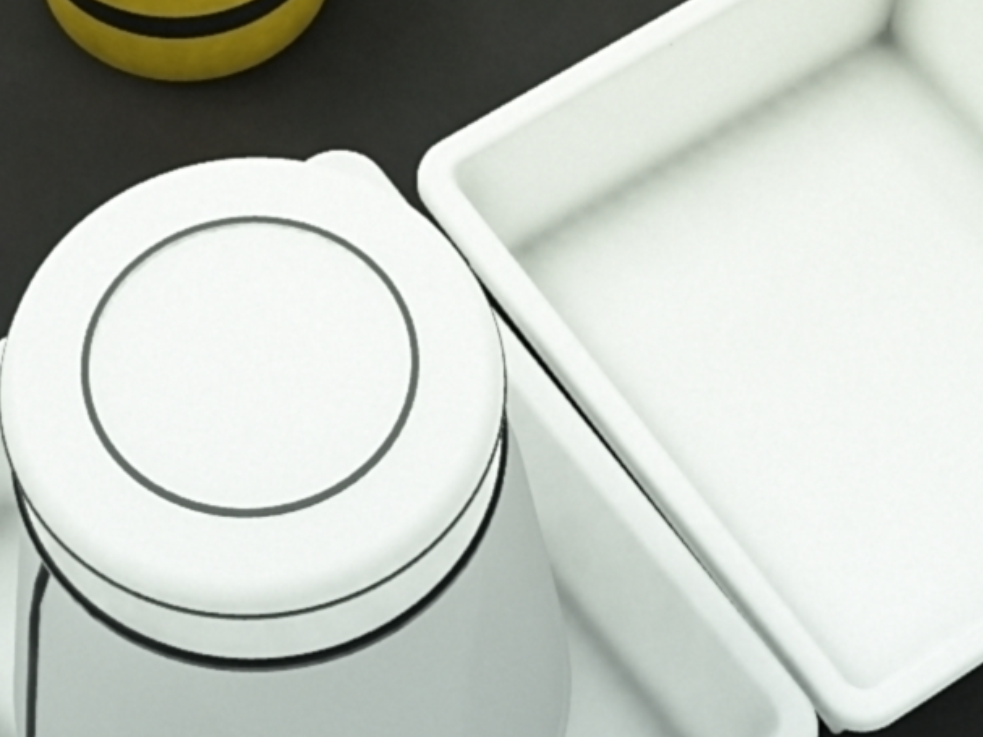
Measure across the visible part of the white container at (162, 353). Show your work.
Real size ≈ 9.9 cm
Edges: (253, 158), (253, 672)
Apparent size = 672 - 158 = 514 px
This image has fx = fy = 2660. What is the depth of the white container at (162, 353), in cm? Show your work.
Depth = focal length · real size / apparent size = 2660 · 9.9 / 514 = 51.2 cm
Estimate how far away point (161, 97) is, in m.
0.726
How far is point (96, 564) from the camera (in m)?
0.486
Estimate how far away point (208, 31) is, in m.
0.708
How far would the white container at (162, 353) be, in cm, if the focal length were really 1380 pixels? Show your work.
Depth = focal length · real size / apparent size = 1380 · 9.9 / 514 = 26.6 cm
